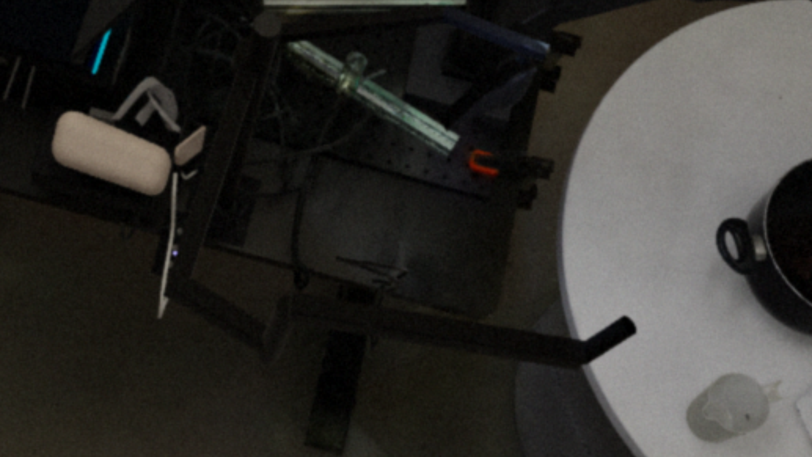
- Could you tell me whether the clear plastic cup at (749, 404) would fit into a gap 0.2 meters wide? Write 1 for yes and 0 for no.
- 1
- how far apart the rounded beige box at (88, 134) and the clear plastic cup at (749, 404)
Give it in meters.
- approx. 0.93 meters
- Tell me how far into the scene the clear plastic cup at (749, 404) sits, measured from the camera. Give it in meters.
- approx. 1.79 meters
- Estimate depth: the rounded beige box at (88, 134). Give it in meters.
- approx. 1.56 meters
